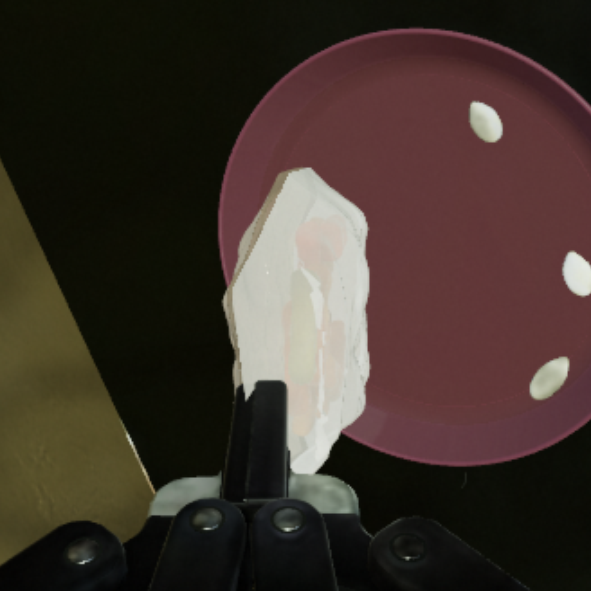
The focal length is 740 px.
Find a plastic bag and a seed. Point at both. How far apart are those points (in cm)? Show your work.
Plastic bag: at (290, 244), depth ≈ 16.9 cm
Seed: at (541, 388), depth ≈ 31.3 cm
Difference across the image ≈ 11.8 cm
Depth difference = 31.3 − 16.9 = 14.4 cm
Total distance = √(difference across the image² + depth difference²) = √(11.8² + 14.4²) = 18.6 cm
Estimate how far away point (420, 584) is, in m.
0.10
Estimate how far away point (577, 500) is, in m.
0.33
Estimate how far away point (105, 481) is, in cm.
44.0
